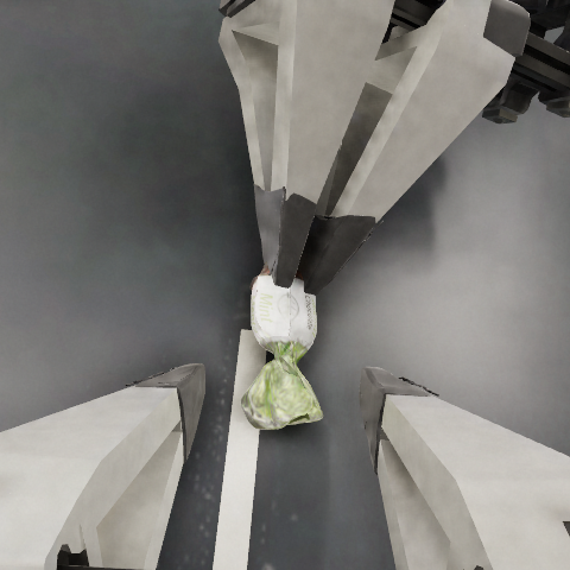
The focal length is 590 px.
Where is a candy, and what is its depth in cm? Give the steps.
Pixel: (277, 391)
Opposite edges: (273, 284), (282, 427)
Size in the image = √((282 - 273)² + (427 - 284)²) = 143 px
True size ≈ 4.1 cm
Distance from the camera = focal length × true size / size in the image = 590 × 4.1 / 143 = 16.9 cm
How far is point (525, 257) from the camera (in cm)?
21.8
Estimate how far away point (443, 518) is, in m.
0.091
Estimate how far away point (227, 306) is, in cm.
18.2
